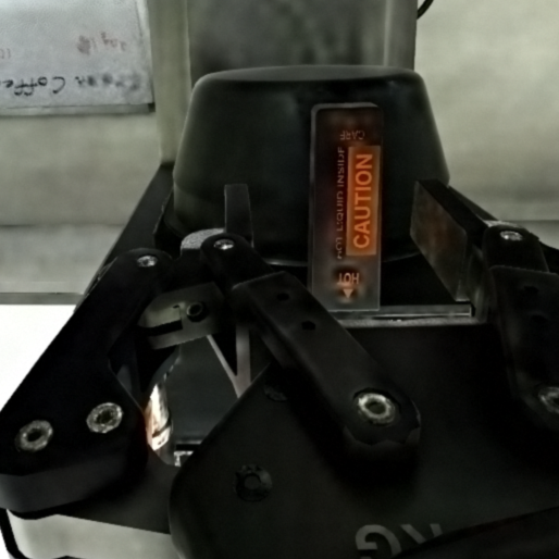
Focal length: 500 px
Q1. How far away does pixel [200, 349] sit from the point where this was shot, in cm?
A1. 21.6

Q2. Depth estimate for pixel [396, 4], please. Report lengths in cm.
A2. 34.8

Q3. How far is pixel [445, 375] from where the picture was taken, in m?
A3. 0.093

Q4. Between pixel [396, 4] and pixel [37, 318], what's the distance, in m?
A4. 0.397

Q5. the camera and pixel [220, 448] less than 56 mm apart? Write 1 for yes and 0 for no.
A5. 0

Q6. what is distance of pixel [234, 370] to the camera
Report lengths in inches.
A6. 4.7

